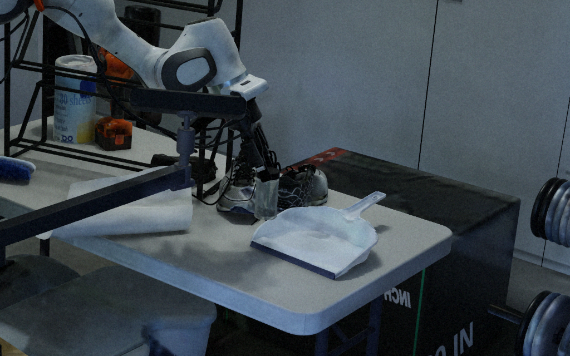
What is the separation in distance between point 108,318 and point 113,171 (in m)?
0.38

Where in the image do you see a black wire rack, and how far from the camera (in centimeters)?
(45,43), 288.6 centimeters

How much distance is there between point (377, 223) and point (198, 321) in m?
0.48

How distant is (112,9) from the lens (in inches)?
86.87

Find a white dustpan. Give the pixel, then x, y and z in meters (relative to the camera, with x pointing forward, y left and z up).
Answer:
(348, 245), at (2.490, -0.137, -0.145)

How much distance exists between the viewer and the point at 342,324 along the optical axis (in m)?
3.63

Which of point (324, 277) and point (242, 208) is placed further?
point (242, 208)

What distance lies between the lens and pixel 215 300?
228.6 cm

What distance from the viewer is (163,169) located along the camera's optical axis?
1.74 metres

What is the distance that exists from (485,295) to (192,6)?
1.70 metres

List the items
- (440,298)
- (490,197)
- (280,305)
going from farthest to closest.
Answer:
(490,197)
(440,298)
(280,305)

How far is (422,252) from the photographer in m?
2.50

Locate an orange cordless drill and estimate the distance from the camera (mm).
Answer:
(114,129), 2932 mm

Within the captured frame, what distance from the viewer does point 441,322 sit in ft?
11.69

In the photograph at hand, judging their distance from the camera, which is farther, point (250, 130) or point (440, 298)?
point (440, 298)

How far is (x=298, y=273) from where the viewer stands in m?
2.34

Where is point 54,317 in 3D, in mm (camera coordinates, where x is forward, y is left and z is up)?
(2631, 527, -320)

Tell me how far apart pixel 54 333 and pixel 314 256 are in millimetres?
622

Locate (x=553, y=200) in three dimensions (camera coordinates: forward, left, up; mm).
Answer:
(2270, -529, -44)

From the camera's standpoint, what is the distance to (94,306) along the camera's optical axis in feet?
8.85

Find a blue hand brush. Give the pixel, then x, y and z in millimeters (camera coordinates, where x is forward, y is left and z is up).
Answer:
(18, 164), at (2719, 630, 31)
